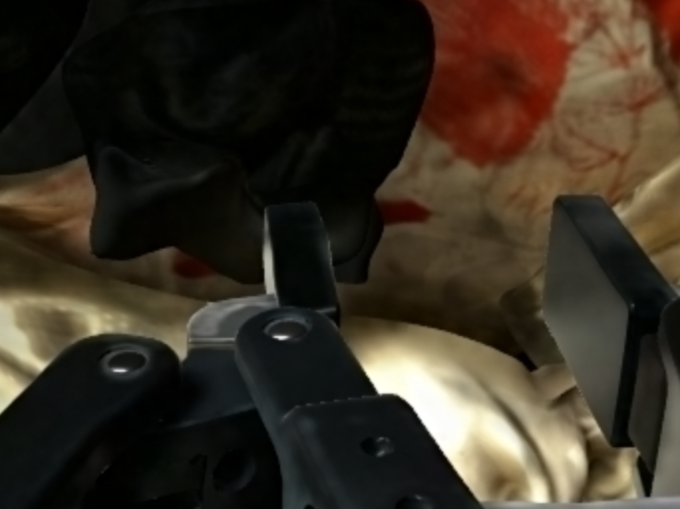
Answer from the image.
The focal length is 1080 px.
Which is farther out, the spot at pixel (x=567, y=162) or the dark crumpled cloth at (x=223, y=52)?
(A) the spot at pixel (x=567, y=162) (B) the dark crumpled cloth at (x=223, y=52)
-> (A)
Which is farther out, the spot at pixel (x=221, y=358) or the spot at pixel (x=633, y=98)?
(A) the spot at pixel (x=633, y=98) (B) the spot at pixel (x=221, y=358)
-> (A)
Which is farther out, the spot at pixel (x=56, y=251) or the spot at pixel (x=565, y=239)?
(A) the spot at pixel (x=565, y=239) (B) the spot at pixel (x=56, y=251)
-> (B)
